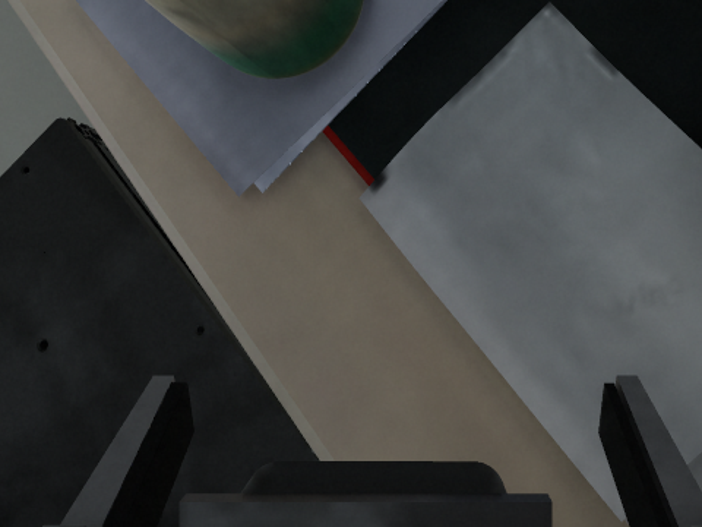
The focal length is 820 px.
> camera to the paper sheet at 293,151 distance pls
10.8 inches from the camera.
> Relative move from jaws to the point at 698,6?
Head 3.5 inches to the right, 2.4 inches up and 4.6 inches forward.
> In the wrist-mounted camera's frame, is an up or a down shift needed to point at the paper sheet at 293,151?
It has to go up to point at the paper sheet at 293,151.
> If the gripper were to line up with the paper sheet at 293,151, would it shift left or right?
The paper sheet at 293,151? left.
